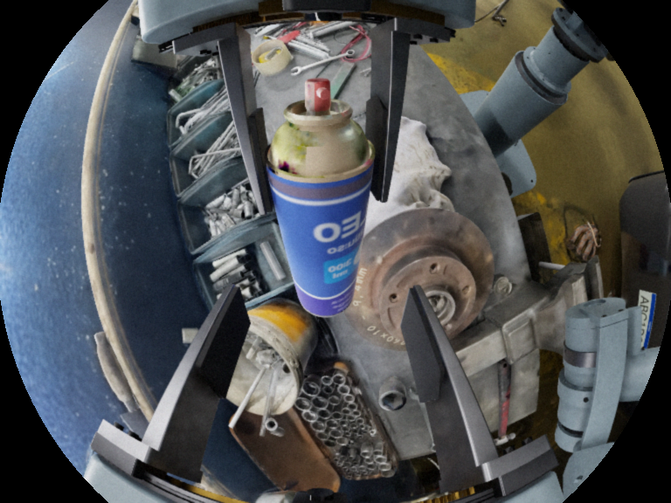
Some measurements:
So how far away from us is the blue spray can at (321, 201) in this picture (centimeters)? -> 10.3 cm
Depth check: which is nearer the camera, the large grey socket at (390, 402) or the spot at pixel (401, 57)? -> the spot at pixel (401, 57)
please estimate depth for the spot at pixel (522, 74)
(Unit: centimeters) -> 29.2 cm
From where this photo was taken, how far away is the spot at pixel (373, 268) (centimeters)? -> 33.0 cm
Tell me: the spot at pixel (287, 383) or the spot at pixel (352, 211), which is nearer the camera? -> the spot at pixel (352, 211)
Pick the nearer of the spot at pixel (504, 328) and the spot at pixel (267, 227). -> the spot at pixel (504, 328)
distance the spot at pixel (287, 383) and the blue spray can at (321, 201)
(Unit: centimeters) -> 39.3 cm
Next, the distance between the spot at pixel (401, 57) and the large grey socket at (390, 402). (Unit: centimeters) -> 50.3 cm
